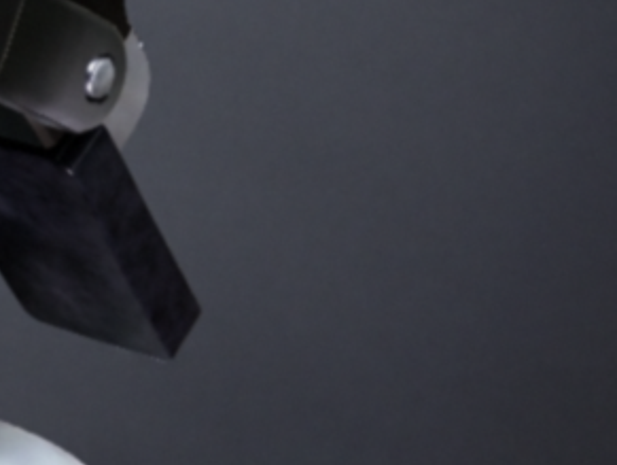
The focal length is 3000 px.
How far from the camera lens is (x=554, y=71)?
75.0cm

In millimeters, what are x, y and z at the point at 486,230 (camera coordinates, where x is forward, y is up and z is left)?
(727, 0, -43)

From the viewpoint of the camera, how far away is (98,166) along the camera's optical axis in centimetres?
31.1

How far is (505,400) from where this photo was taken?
707 mm

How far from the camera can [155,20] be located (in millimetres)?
744

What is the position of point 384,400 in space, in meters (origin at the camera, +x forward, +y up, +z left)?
(0.703, -0.039, -0.018)

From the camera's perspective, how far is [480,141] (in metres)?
0.739

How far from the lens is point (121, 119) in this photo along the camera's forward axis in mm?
318

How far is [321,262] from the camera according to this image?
28.27 inches

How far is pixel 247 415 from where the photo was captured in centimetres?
69.7

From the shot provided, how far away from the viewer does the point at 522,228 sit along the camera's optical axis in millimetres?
729
